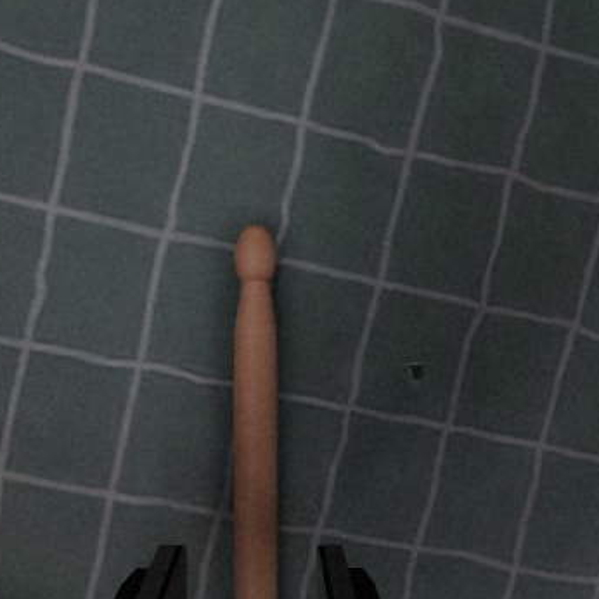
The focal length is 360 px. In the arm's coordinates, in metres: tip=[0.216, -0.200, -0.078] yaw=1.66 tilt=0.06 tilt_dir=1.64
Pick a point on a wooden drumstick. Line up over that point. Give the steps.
Wooden drumstick: pixel (258, 239)
Spot straight below the gripper: (251, 532)
Offset right in the picture ≈ 0.003 m
Offset up in the picture ≈ 0.096 m
Picture right, in the arm's axes = (cos(yaw), sin(yaw)) = (cos(1.66), sin(1.66)) = (-0.089, 0.996)
Picture up, in the arm's axes = (-sin(yaw), cos(yaw)) = (-0.996, -0.089)
Move = offset right × picture right + offset up × picture up = 0.003 × (-0.089, 0.996) + 0.096 × (-0.996, -0.089) = (-0.096, -0.006) m
Target = tip + move = (0.216, -0.200) + (-0.096, -0.006) = (0.120, -0.206) m
Length of the move = √((-0.096)² + (-0.006)²) = 0.096 m
Lined up before moving (within 0.02 m)? 0.096 ≥ 0.02, so no
